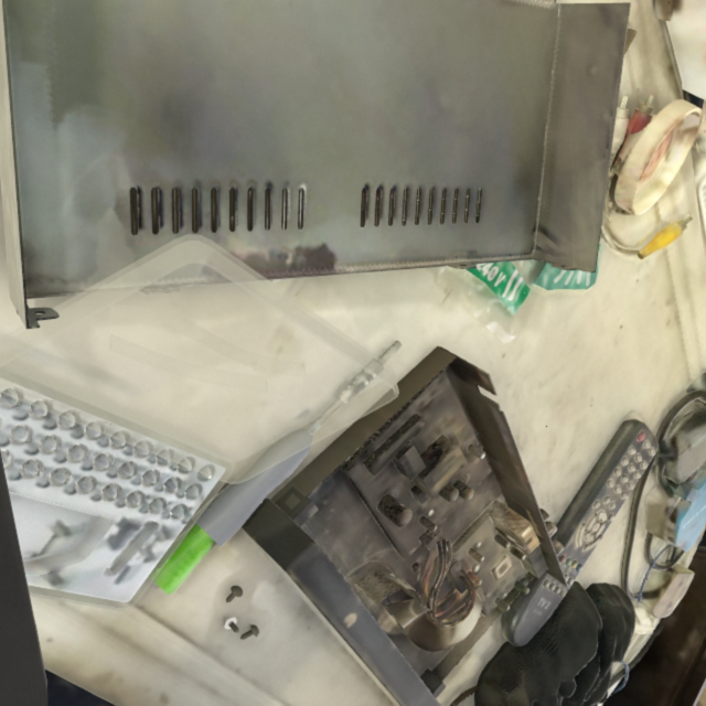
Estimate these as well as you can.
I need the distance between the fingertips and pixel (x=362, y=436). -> 35.7 cm
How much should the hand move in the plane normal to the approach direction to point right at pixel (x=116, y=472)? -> left 14.1 cm / down 9.7 cm
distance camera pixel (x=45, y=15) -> 24.9 cm
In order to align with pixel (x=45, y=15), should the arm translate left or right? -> left
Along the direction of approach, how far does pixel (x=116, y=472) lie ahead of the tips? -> 22.8 cm
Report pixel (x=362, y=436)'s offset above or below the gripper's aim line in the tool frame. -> down 12.3 cm
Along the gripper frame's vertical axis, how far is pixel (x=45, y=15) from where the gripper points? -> up 6.3 cm
